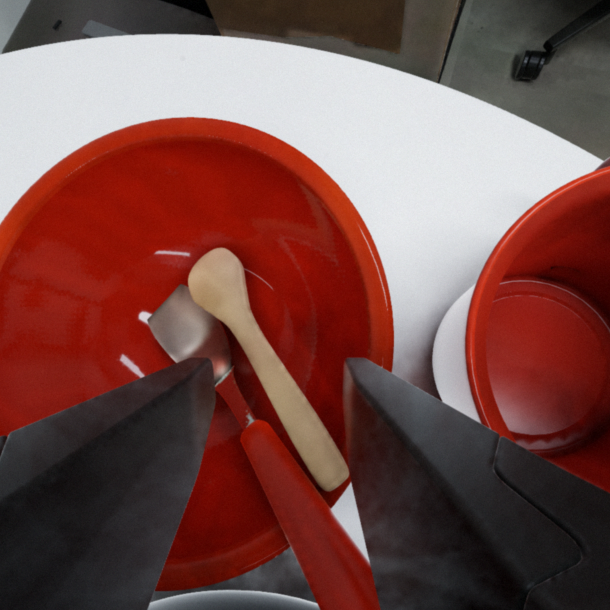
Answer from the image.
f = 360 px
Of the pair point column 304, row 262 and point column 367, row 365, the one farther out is point column 304, row 262.
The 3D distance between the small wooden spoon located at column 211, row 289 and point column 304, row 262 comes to 4.4cm.
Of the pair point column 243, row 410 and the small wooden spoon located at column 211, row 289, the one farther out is the small wooden spoon located at column 211, row 289.
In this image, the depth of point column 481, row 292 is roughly 8.4cm.
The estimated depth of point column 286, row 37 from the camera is 41.6cm.
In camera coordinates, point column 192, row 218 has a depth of 16.6cm.
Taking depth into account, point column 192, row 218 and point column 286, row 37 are 36.3cm apart.
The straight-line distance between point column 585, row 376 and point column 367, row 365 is 13.6cm.
